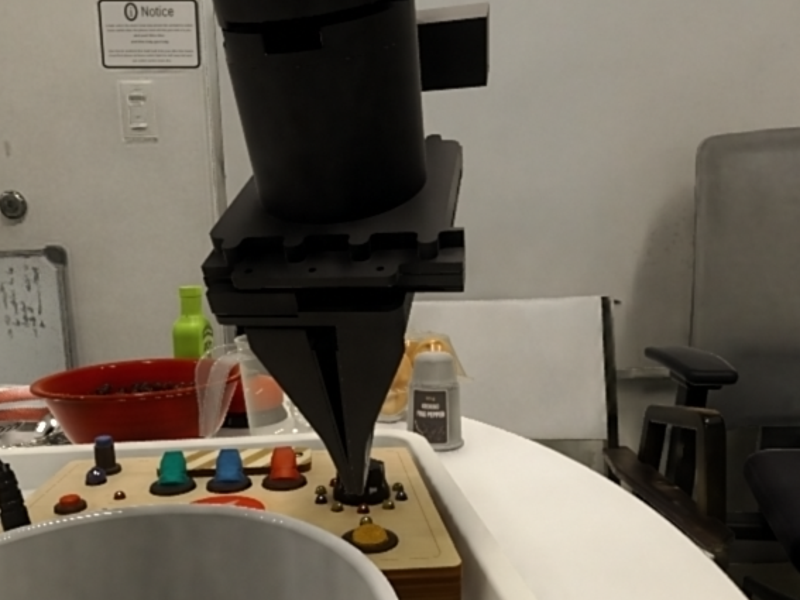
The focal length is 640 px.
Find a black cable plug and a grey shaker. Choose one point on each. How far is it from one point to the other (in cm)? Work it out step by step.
Black cable plug: at (16, 508), depth ≈ 24.3 cm
Grey shaker: at (440, 403), depth ≈ 47.1 cm
Gap across the image ≈ 19.6 cm
Depth gap = 47.1 - 24.3 = 22.8 cm
Straight-line distance = √(gap across the image² + depth gap²) = √(19.6² + 22.8²) = 30.1 cm
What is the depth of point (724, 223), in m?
1.255
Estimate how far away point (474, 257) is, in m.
1.416
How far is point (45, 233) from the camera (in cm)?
139.1
